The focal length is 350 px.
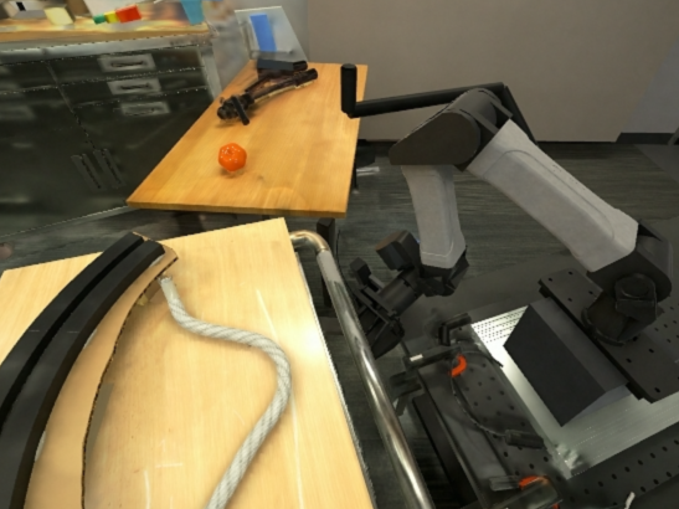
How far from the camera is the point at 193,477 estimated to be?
0.384 m

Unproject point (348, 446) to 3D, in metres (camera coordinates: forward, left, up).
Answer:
(0.400, -0.011, -0.217)

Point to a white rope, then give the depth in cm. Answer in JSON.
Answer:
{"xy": [267, 423], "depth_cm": 40.3}

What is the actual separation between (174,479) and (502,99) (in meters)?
0.799

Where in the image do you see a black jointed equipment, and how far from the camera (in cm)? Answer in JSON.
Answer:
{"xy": [238, 104], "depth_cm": 126.8}

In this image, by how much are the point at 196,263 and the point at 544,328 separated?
0.551 meters

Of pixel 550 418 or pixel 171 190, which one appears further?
pixel 171 190

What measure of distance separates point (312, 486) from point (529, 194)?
15.92 inches

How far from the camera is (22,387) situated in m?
0.398

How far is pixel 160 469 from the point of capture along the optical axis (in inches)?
15.37

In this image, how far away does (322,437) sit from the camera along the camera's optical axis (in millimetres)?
407

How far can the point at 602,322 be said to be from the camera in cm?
43.4

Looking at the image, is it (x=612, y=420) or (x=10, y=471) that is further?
(x=612, y=420)

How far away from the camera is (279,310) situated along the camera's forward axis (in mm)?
530

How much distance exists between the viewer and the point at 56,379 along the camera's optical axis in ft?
1.298

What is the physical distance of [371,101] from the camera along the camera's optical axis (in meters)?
0.579

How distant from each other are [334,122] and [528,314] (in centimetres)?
107.2

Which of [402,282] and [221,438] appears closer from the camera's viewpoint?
[221,438]

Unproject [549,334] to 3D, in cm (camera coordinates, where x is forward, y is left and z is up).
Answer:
(47.7, -29.7, -11.2)
